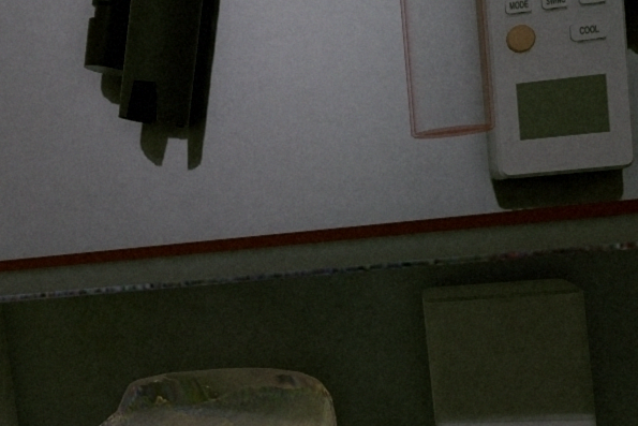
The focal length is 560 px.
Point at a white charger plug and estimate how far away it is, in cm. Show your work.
Pixel: (480, 388)
Endpoints: (431, 380), (590, 364)
Span in pixels = √((590 - 431)² + (380 - 364)²) = 160 px
Real span ≈ 5.5 cm
Distance from the camera = focal length · real span / span in pixels = 560 · 5.5 / 160 = 19.2 cm
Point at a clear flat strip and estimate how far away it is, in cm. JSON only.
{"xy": [447, 96], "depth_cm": 18.0}
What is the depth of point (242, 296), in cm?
25.0
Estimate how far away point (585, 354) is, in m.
0.196
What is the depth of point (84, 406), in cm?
26.6
